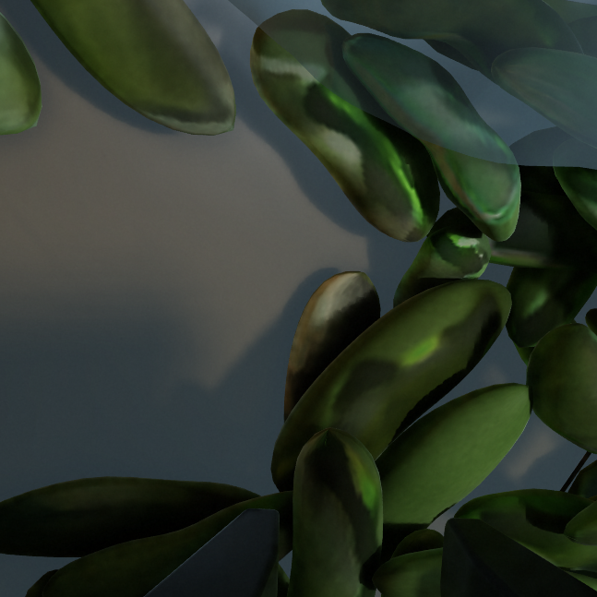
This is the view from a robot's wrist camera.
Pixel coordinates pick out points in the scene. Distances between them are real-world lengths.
[INFO] point (145, 60) → point (505, 233) length: 5.7 cm.
[INFO] point (505, 233) range from camera: 12.4 cm.
[INFO] range to point (182, 18): 10.6 cm.
[INFO] point (443, 242) camera distance: 13.2 cm.
[INFO] depth diff point (556, 512) - point (145, 60): 2.4 cm.
[INFO] point (443, 242) to point (397, 296) dist: 1.4 cm.
[INFO] point (397, 296) camera distance: 14.2 cm.
[INFO] point (324, 148) camera depth: 12.3 cm.
